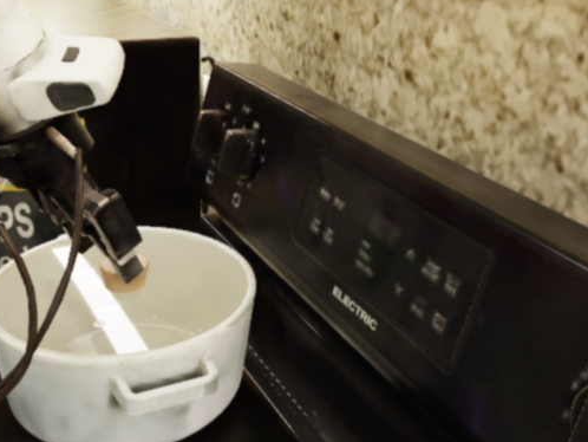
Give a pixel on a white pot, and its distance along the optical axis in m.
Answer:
[85,415], 0.611 m

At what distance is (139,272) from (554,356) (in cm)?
37.2

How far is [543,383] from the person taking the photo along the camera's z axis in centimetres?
43.2

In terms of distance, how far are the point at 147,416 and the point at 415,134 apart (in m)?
0.35

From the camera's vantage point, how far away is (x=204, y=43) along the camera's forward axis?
1116mm

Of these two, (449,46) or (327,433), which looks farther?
(327,433)

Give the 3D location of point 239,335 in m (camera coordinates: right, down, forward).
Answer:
(-0.049, 0.103, 0.661)

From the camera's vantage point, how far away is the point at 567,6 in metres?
0.50

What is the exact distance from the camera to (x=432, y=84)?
645 mm

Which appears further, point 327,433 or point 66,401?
point 327,433

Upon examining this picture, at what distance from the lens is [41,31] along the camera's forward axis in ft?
1.74

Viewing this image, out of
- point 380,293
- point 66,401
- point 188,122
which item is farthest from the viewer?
point 188,122

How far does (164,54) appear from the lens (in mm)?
980

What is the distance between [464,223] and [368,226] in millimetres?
105

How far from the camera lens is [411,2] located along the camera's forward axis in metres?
0.65

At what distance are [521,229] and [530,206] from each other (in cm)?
5.3

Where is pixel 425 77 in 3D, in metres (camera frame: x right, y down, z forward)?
(0.120, -0.131, 0.653)

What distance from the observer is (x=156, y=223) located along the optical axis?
1.07 meters
